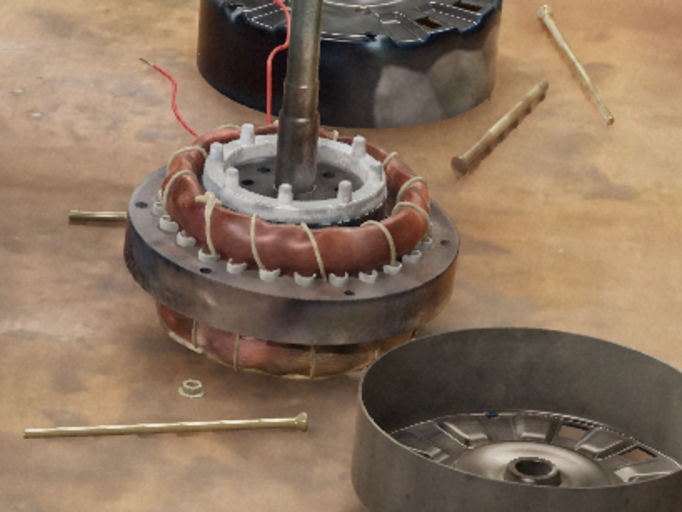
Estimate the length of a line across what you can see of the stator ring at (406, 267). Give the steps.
Actual size ≈ 13.4 cm
Edge pixels: (125, 236), (454, 274)
Apparent size = √((454 − 125)² + (274 − 236)²) = 331 px
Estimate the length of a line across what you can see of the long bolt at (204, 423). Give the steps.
Actual size ≈ 11.2 cm
Edge pixels: (25, 429), (308, 421)
Apparent size = √((308 − 25)² + (429 − 421)²) = 283 px
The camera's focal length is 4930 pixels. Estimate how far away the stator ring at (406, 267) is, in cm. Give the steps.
Distance = focal length × actual size ÷ apparent size = 4930 × 13.4 ÷ 331 = 199.6 cm
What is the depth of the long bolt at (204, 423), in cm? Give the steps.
Distance = focal length × actual size ÷ apparent size = 4930 × 11.2 ÷ 283 = 195.1 cm
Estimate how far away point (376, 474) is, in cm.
185.9
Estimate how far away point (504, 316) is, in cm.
206.9
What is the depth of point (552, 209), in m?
2.171
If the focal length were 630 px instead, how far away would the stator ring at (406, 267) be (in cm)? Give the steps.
Distance = focal length × actual size ÷ apparent size = 630 × 13.4 ÷ 331 = 25.5 cm
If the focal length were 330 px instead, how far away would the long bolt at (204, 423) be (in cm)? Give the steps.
Distance = focal length × actual size ÷ apparent size = 330 × 11.2 ÷ 283 = 13.1 cm
